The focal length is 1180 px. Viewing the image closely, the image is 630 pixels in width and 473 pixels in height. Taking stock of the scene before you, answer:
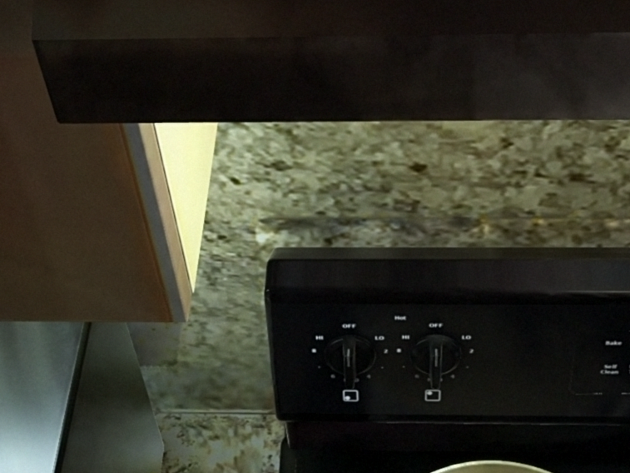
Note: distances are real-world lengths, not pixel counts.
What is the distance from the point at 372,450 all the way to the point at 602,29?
866 millimetres

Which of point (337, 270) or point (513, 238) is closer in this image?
point (337, 270)

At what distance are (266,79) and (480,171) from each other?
0.619 meters

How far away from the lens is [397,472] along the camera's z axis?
1.176m

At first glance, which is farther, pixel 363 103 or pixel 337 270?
pixel 337 270

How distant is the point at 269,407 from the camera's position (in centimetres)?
129.5

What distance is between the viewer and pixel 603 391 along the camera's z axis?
1026 millimetres

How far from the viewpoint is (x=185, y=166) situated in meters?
0.655

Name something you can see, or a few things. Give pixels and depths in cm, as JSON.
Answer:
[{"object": "burner knob", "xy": [434, 351], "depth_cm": 98.3}]

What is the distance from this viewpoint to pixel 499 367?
1.016 meters

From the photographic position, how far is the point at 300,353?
1.020 m

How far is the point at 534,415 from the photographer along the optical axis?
1.051m

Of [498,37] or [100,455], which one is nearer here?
[498,37]

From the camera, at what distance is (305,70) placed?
0.388 metres

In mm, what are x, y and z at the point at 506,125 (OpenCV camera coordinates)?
(153, -89, 948)

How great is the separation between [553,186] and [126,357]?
16.41 inches

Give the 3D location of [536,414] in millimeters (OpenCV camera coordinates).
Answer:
(196, 158, 1048)

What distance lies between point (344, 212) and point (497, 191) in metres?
0.134
